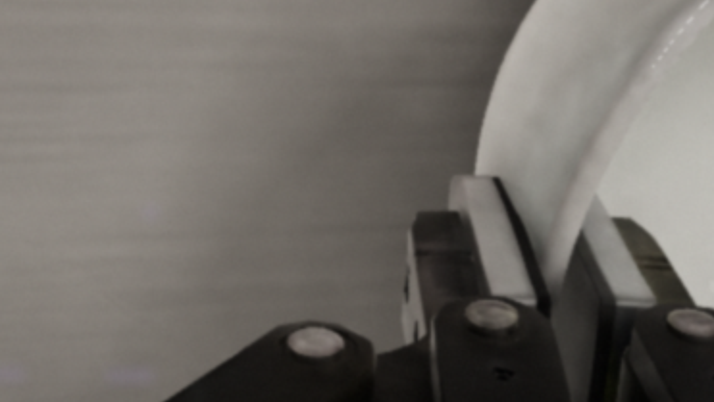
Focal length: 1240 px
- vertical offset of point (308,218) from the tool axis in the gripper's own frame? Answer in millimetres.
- 19 millimetres down
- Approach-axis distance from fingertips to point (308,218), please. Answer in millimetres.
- about 45 millimetres
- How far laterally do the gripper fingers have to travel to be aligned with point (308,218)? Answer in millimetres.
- 27 millimetres left
